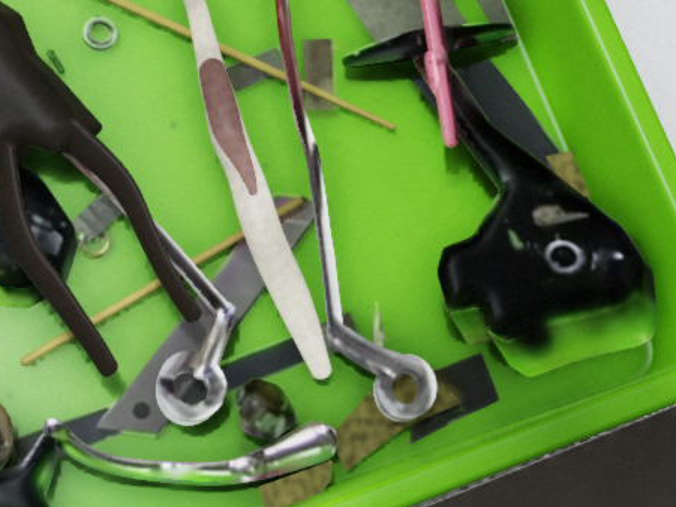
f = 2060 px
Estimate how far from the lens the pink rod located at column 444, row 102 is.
about 27.6 inches
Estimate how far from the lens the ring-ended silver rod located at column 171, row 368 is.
about 26.8 inches
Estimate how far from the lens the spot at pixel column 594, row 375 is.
about 28.2 inches
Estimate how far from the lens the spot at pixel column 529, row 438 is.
about 26.3 inches
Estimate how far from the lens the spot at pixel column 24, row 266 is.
about 26.6 inches
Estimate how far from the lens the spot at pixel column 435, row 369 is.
about 27.9 inches
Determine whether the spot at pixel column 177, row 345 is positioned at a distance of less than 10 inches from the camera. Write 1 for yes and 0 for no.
0
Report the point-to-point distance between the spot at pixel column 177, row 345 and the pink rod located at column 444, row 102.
about 4.8 inches
